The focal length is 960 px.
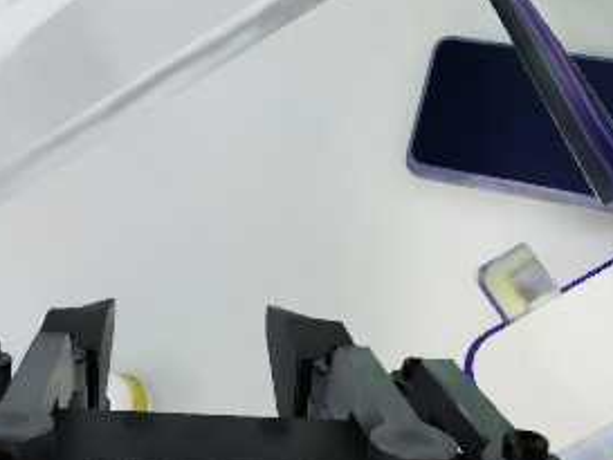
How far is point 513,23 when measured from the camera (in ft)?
0.943

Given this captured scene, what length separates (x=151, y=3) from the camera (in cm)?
84.2

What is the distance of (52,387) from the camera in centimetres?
13.8

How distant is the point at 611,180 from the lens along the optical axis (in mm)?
277

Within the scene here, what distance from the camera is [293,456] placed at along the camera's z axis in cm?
13.3

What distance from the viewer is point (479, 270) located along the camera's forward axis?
511 millimetres

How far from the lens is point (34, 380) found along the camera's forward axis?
13.4cm
